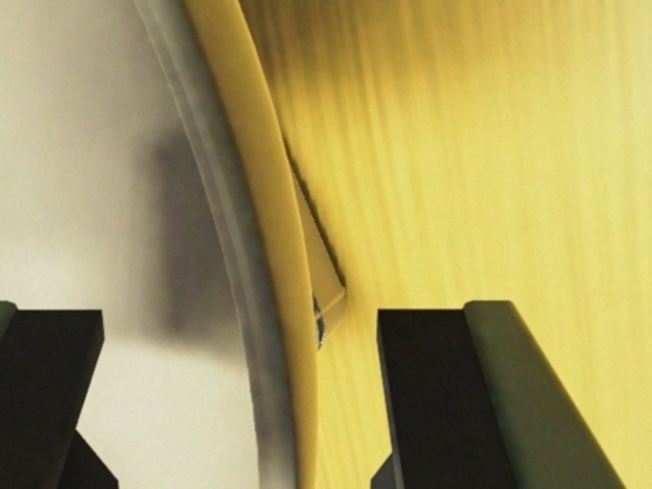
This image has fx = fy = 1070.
**Question:** distance camera the spot at pixel x=561, y=293
**Answer:** Roughly 34.9 cm from the viewpoint.

**Question:** distance camera the spot at pixel x=270, y=190
**Answer:** Roughly 8.4 cm from the viewpoint.

**Question:** distance camera the spot at pixel x=634, y=63
**Answer:** Roughly 30.7 cm from the viewpoint.

**Question:** distance camera the spot at pixel x=25, y=312
**Answer:** Roughly 9.1 cm from the viewpoint.

**Question:** distance camera the spot at pixel x=153, y=486
**Answer:** Roughly 12.6 cm from the viewpoint.

